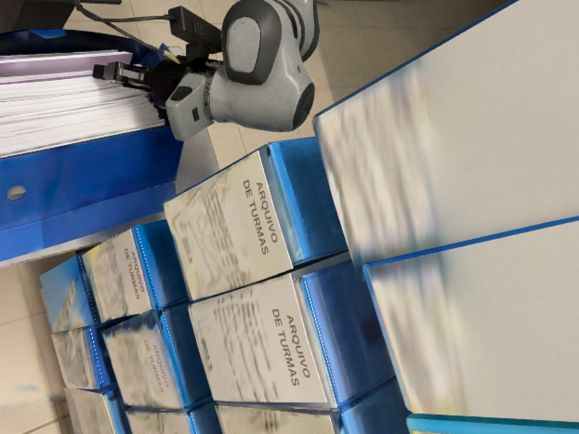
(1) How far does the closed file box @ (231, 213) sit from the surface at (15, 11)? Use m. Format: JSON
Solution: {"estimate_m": 0.943}
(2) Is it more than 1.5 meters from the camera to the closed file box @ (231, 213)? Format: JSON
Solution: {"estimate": false}
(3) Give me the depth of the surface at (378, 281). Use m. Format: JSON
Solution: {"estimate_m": 0.476}
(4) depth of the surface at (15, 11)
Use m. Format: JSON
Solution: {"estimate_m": 1.253}
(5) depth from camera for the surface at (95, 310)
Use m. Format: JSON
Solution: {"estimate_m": 1.084}
